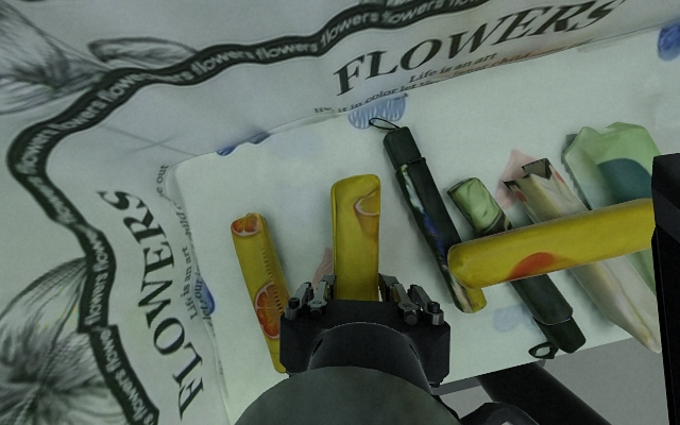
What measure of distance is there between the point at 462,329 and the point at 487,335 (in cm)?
3.4

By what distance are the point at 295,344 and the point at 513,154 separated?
0.356 meters

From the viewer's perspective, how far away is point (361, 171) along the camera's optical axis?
303 millimetres

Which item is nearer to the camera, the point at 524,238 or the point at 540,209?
the point at 524,238

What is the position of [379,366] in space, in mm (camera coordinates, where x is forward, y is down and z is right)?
(64, 48, 12)

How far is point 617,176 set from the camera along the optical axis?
0.248 meters

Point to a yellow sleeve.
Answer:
(355, 278)

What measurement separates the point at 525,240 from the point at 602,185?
16.7 centimetres

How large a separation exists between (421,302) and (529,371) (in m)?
0.506

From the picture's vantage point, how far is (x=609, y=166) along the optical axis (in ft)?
0.821

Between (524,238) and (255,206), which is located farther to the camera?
(255,206)

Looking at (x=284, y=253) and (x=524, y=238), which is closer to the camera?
(x=524, y=238)

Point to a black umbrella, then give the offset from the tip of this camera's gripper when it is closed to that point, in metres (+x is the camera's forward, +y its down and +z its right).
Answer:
[400, 149], offset (0.038, -0.151, 0.057)

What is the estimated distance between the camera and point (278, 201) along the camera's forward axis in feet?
1.020

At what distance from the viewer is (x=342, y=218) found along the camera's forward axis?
0.658 feet

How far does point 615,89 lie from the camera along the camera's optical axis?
282mm

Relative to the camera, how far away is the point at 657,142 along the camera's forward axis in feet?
0.918

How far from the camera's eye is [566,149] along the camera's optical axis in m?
0.287

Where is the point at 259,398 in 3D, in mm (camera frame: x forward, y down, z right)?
(46, 41, -18)
